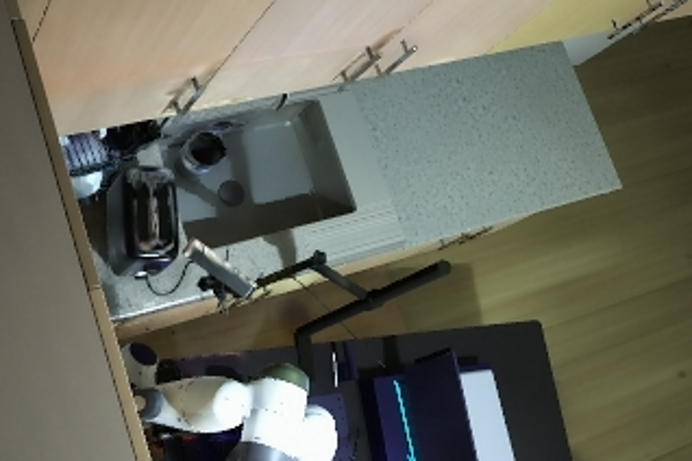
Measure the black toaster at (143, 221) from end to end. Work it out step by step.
True span ≈ 29.5 cm
Edge pixels: (143, 165), (143, 280)
Span in the image = 280 - 165 = 115 px
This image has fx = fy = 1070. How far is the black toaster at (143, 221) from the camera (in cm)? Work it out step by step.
Distance from the camera = focal length * true span / span in the image = 1070 * 29.5 / 115 = 274.5 cm
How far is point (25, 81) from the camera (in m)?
1.369
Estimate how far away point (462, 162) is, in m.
3.271
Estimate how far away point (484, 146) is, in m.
3.322
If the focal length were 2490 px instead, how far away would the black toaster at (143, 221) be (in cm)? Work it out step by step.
Distance from the camera = focal length * true span / span in the image = 2490 * 29.5 / 115 = 638.7 cm
